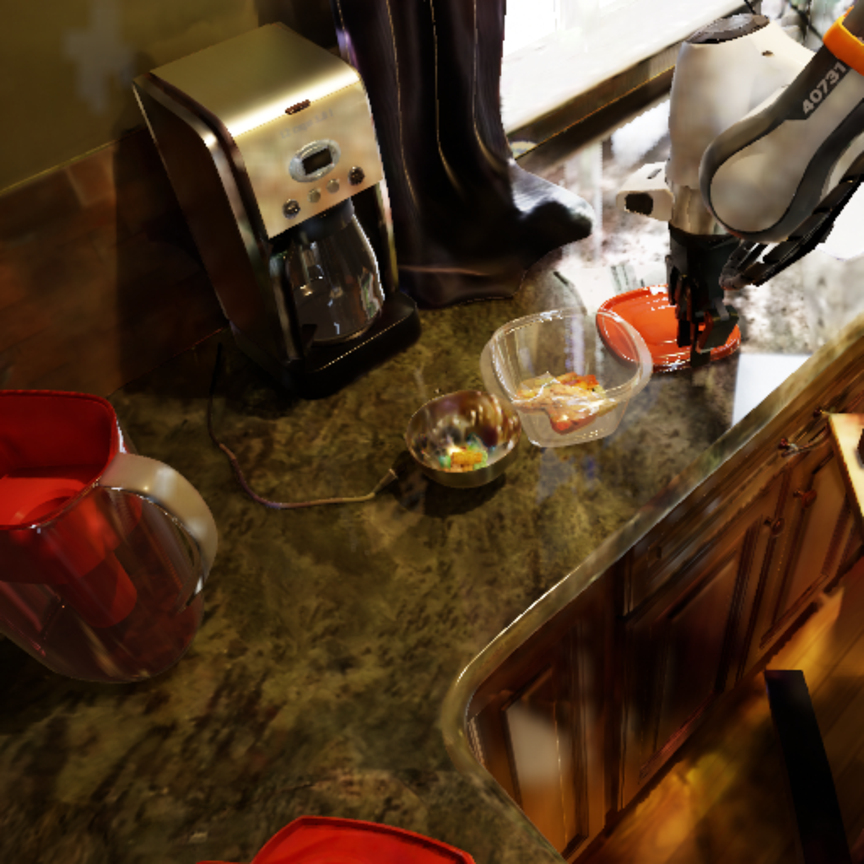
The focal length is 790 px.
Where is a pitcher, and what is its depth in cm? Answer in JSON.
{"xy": [132, 579], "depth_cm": 64.1}
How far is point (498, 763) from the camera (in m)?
0.893
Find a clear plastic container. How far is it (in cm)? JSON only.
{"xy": [569, 350], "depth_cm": 91.6}
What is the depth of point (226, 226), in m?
0.862
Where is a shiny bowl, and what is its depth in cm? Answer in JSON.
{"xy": [481, 427], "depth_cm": 87.6}
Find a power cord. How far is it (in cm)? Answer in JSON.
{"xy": [387, 483], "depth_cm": 84.6}
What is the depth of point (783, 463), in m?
1.033
